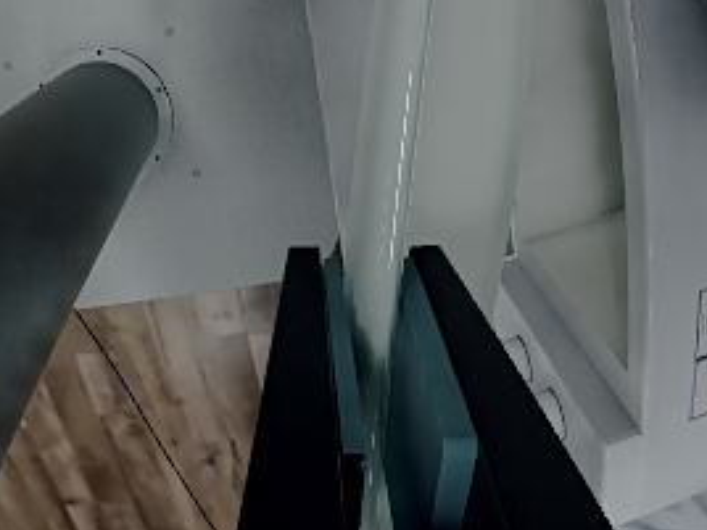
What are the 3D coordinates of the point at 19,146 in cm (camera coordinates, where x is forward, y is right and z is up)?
(45.7, -24.6, 8.5)

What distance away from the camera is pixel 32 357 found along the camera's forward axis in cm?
35.3

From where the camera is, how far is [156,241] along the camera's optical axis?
2.958 ft

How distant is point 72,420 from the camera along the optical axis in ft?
5.022

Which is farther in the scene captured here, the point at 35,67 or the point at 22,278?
the point at 35,67

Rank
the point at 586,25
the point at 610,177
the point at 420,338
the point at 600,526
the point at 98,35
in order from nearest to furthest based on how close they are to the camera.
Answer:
the point at 600,526 → the point at 420,338 → the point at 586,25 → the point at 610,177 → the point at 98,35

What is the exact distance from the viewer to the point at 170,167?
2.815ft

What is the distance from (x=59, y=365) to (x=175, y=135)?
859mm

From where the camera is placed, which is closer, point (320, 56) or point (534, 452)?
point (534, 452)

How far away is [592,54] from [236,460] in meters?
1.400

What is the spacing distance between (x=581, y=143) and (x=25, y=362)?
1.402 ft

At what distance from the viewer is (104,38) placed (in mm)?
772

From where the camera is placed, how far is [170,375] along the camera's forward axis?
4.924ft

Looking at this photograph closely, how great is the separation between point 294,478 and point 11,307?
1.105 feet

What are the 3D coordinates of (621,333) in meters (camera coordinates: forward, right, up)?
(0.412, 0.170, -0.045)

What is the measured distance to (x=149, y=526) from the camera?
1.717m

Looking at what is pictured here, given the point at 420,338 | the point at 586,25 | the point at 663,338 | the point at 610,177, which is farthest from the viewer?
the point at 610,177

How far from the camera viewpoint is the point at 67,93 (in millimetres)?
608

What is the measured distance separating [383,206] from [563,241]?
1.599 ft

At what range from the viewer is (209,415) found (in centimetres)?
156.4

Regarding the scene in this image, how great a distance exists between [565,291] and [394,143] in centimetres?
42.7

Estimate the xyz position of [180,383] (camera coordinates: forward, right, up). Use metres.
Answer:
(1.514, -0.390, -0.275)
